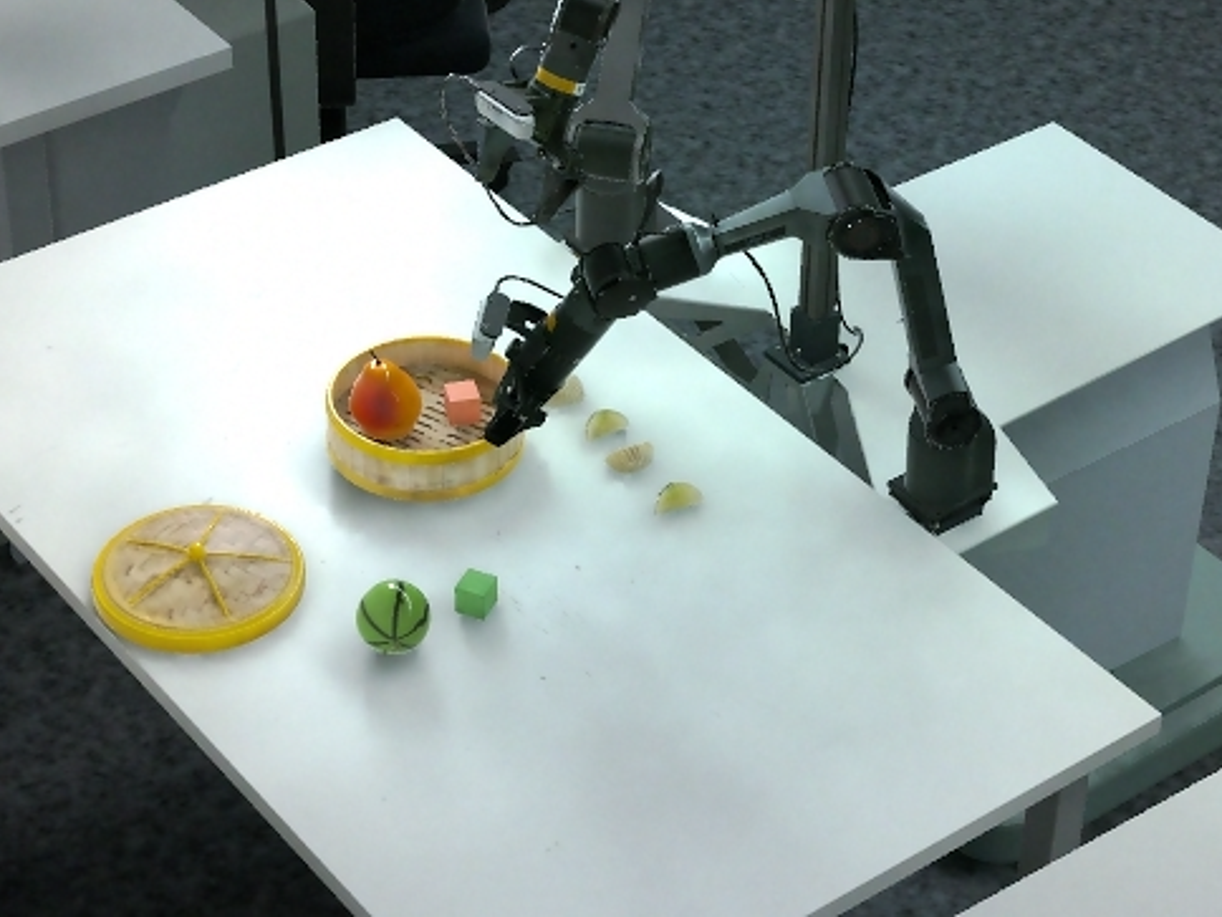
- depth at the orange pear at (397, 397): 3.45 m
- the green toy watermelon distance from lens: 3.20 m
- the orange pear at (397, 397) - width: 0.08 m
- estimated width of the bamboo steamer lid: 0.22 m
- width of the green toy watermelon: 0.07 m
